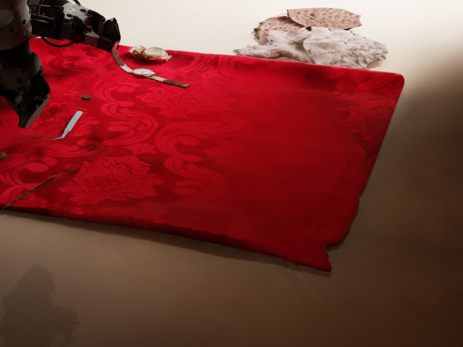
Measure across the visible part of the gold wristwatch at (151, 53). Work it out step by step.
True span: about 8.6 cm
Endpoints: (129, 50), (172, 56)
Apparent span = sqrt((172 - 129)^2 + (56 - 50)^2) = 43 px
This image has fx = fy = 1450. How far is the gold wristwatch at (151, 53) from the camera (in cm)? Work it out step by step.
Distance = focal length * true span / apparent span = 1450 * 8.6 / 43 = 290.0 cm
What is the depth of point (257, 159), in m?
2.301
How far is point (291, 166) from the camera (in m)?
2.274
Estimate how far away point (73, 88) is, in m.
2.572
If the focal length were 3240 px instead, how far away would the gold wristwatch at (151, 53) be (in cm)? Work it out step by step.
Distance = focal length * true span / apparent span = 3240 * 8.6 / 43 = 648.0 cm
